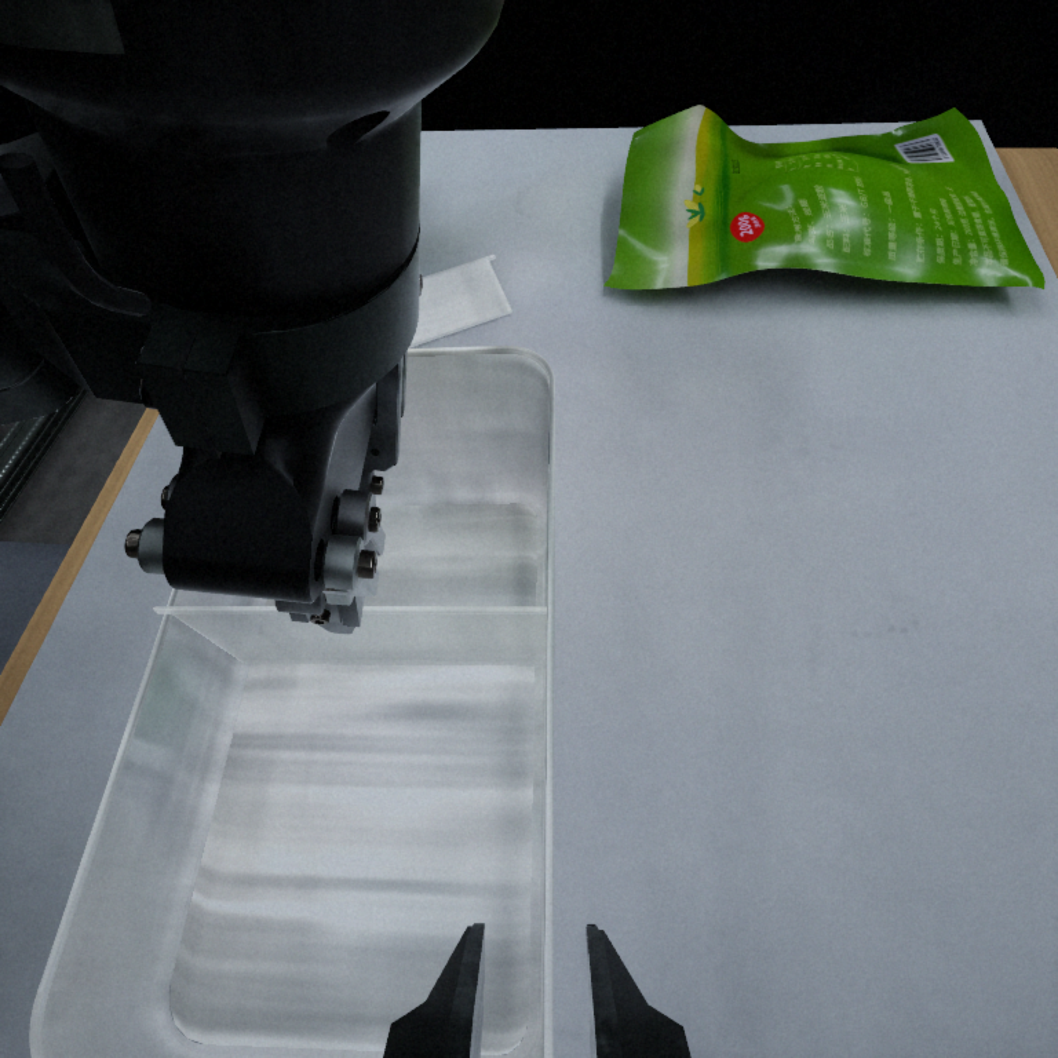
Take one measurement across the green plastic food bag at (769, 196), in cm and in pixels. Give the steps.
Real size ~ 21.7 cm
Edges: (622, 196), (1007, 196)
Size in the image = 1007 - 622 = 385 px
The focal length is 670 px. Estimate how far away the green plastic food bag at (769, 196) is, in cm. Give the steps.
Distance = focal length * real size / size in the image = 670 * 21.7 / 385 = 37.8 cm
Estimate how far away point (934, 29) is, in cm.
112.5
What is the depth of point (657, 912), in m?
0.228
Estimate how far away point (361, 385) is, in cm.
10.8
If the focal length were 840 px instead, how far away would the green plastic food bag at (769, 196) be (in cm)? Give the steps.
Distance = focal length * real size / size in the image = 840 * 21.7 / 385 = 47.3 cm
